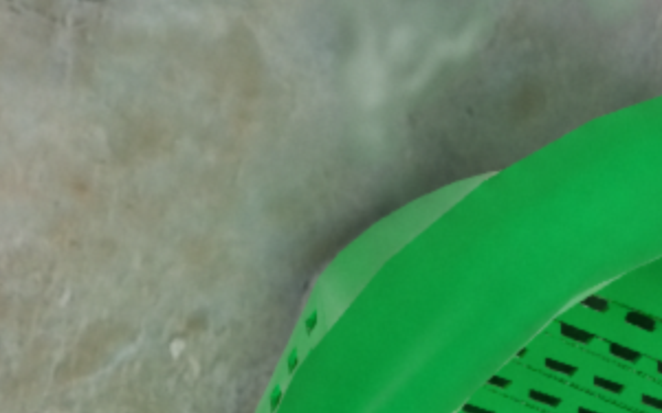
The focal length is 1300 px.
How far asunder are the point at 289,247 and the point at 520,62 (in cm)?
5.4

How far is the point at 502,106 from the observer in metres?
0.240

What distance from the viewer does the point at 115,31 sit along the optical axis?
0.215m

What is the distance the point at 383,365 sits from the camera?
0.432ft

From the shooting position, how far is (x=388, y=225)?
0.219m

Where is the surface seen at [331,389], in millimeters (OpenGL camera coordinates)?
(0, -19, -133)

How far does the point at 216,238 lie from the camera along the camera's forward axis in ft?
0.756

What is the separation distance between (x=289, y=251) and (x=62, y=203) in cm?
4.2

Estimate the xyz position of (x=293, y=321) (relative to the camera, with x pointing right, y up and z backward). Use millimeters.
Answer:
(-7, -21, -239)

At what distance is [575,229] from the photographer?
0.132m

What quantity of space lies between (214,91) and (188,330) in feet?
0.144

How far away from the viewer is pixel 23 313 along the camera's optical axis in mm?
224

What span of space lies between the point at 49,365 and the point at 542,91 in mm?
102

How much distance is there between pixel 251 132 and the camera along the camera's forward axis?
227 millimetres

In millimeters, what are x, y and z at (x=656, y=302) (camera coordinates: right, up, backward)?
(63, -18, -254)

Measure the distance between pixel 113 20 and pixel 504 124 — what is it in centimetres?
7.5

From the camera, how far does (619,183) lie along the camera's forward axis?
0.438ft

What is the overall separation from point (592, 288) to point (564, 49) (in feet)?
0.363
